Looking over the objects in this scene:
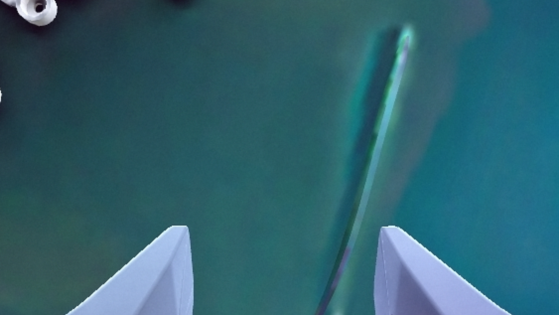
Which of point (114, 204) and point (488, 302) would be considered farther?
point (114, 204)

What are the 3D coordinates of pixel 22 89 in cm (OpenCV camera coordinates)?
(-6.6, -1.7, 16.7)

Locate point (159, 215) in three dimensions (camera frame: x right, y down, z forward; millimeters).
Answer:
(-31, 15, 166)

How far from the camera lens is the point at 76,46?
16.8 centimetres

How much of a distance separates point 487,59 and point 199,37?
0.247 feet

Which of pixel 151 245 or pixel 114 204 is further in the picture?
pixel 114 204

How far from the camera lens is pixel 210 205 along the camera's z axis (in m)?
0.17

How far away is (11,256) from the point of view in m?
0.17

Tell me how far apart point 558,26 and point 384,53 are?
0.05 m

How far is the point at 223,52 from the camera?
0.17m

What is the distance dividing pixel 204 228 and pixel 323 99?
0.148ft

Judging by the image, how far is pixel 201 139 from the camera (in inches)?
6.59

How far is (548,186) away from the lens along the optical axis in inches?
6.62

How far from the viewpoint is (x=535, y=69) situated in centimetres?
17.0

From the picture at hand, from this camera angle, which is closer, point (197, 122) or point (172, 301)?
point (172, 301)

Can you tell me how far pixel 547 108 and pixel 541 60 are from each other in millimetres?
13

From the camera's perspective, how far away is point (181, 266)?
0.09 meters

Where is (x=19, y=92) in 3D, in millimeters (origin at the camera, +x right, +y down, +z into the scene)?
(-67, -17, 167)

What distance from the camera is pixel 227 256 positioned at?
166mm

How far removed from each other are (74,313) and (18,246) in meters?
0.11
